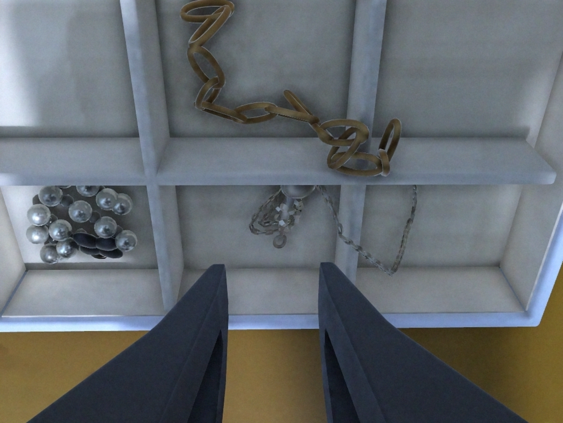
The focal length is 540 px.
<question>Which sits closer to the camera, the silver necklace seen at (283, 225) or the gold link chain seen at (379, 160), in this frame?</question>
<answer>gold link chain</answer>
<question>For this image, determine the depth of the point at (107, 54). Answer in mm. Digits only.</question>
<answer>123</answer>
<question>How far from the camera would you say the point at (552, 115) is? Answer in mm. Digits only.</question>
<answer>129</answer>
